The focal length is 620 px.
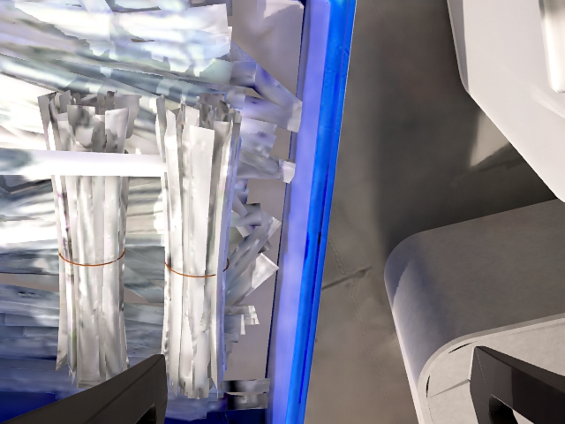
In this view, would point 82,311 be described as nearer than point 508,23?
No

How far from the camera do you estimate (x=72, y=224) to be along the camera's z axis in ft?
1.735

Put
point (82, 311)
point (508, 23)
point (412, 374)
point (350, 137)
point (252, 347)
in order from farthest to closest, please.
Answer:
point (252, 347) > point (350, 137) > point (82, 311) > point (412, 374) > point (508, 23)

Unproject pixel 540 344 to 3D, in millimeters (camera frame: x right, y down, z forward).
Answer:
(197, 100, 470)

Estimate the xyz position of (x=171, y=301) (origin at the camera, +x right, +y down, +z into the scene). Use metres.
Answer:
(-0.103, 0.083, 0.575)

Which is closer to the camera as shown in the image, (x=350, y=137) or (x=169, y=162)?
(x=169, y=162)

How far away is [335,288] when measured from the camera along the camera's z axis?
732 mm

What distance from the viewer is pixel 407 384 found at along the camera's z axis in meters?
0.785

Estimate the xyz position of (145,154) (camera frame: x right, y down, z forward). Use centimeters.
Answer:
(-11.5, -4.9, 51.8)

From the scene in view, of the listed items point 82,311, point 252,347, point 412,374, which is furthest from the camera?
point 252,347

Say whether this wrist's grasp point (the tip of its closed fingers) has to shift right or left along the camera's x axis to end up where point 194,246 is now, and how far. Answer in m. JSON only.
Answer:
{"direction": "left", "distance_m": 0.085}

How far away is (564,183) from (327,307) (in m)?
0.414

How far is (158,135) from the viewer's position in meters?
0.508

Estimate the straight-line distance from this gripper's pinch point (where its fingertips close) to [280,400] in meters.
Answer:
0.429

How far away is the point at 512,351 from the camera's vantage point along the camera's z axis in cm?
47.2

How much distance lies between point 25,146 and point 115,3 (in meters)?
0.167

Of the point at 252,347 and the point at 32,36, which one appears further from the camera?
the point at 252,347

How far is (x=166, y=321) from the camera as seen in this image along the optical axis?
1.921 ft

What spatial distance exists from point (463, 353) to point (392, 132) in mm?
268

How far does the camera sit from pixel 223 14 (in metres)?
0.503

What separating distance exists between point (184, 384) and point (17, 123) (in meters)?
0.291

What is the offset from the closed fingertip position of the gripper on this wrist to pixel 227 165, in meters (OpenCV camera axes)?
(-0.054, -0.081, 0.330)

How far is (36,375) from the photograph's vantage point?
2.358 ft

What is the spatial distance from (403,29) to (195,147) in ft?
0.873

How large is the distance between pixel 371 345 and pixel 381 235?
15.0 centimetres

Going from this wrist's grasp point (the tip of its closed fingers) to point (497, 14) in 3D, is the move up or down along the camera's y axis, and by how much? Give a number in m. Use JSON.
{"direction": "up", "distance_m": 0.174}

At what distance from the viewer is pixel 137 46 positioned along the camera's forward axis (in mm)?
510
